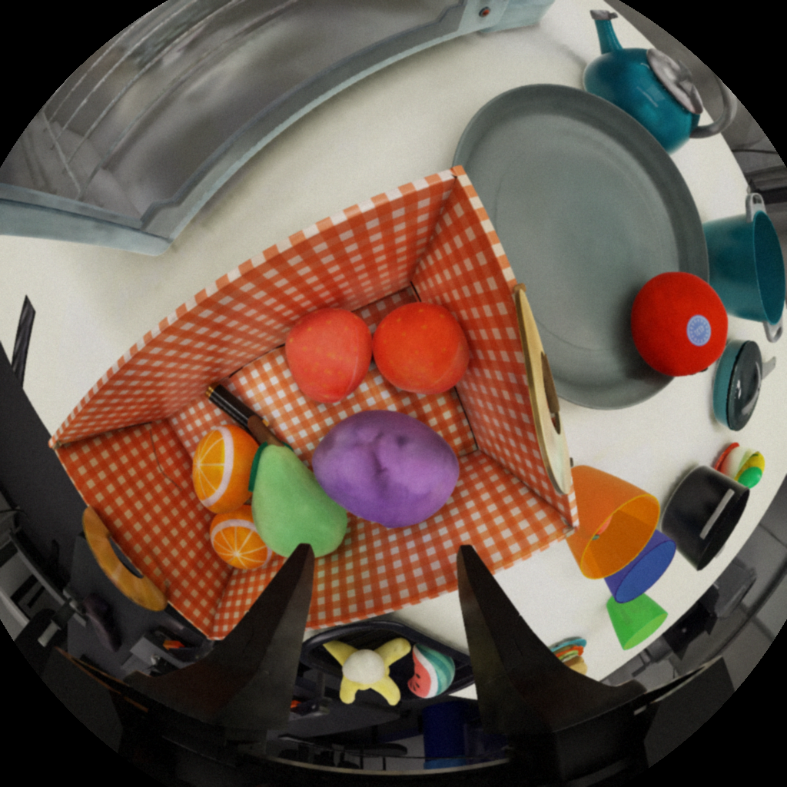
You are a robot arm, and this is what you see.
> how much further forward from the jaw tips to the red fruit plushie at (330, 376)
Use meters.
The gripper's remaining advance to be level with the red fruit plushie at (330, 376) is 0.08 meters.
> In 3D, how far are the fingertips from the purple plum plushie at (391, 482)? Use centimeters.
The purple plum plushie at (391, 482) is located 4 centimeters from the end effector's fingertips.
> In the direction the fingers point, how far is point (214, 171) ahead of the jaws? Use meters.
The remaining forward travel before the fingers are even with point (214, 171) is 0.11 meters.
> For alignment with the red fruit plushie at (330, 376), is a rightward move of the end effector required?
no
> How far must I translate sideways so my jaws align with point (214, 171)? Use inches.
The horizontal offset in the image from the tool tip to point (214, 171) is 4 inches left.
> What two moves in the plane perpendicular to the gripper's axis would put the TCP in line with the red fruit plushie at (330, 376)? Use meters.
The sideways and vertical offset from the gripper's axis to the red fruit plushie at (330, 376) is 0.03 meters left and 0.03 meters up.
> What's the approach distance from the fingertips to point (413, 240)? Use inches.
Looking down the gripper's axis, the fingertips are behind point (413, 240) by 3 inches.
